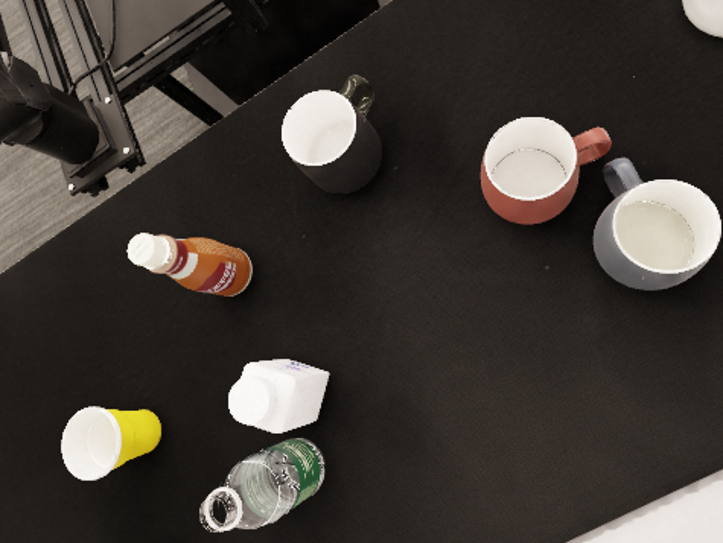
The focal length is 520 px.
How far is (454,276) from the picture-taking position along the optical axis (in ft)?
1.80

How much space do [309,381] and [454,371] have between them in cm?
14.8

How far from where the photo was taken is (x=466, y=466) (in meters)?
0.52

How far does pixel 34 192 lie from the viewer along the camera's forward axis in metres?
1.74

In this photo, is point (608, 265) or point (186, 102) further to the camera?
point (186, 102)

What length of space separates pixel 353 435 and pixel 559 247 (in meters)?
0.29

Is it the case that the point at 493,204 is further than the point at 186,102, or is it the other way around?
the point at 186,102

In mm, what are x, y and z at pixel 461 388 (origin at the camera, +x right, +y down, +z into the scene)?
(102, 119, 533)

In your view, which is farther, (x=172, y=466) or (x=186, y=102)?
(x=186, y=102)

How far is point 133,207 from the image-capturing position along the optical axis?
0.68 m

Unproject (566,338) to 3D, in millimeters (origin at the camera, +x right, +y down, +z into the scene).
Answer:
(202, 65, 511)

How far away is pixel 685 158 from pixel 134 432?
638 mm

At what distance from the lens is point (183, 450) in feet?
2.01

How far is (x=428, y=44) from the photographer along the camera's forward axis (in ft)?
1.95

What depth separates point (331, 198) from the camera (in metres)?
0.60

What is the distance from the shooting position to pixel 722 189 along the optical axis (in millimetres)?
489

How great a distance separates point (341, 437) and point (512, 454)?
17.5 centimetres
